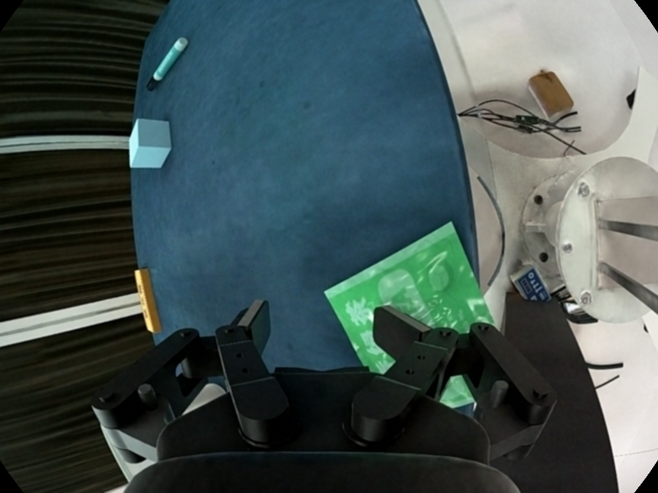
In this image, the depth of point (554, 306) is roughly 45 cm.
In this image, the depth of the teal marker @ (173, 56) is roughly 29 cm.
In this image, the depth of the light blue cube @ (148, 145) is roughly 28 cm.
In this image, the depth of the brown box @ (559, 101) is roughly 46 cm.
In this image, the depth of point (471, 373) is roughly 10 cm.
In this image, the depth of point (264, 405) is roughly 5 cm.
